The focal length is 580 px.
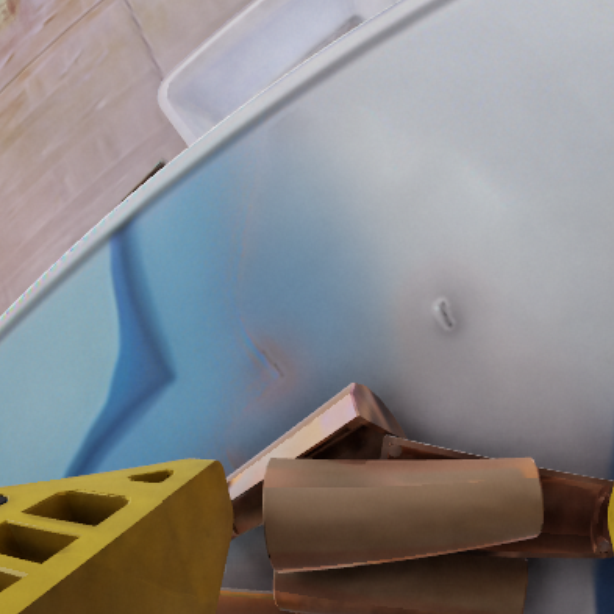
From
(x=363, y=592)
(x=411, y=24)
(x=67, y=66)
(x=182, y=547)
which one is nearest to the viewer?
(x=182, y=547)

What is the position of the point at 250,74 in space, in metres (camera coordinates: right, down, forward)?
(-0.078, -0.290, 0.688)

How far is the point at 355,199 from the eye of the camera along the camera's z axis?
12.1 cm

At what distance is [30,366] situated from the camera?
144 millimetres

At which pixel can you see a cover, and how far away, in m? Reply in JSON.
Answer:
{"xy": [371, 510], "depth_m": 0.091}

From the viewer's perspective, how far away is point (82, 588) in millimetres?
50

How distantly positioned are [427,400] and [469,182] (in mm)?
46

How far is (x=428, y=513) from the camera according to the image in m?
0.090

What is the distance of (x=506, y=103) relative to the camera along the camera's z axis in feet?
0.371

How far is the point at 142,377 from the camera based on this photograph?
0.133 m

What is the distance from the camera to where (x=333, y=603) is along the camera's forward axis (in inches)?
3.95

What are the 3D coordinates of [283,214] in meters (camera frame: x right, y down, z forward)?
(-0.005, -0.020, 0.126)

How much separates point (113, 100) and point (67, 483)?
83.8cm

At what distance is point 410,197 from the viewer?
0.118 meters

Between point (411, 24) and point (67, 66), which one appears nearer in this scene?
point (411, 24)

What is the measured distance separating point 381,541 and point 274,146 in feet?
0.283

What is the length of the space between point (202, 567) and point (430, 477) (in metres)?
0.041

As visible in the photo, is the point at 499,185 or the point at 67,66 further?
the point at 67,66
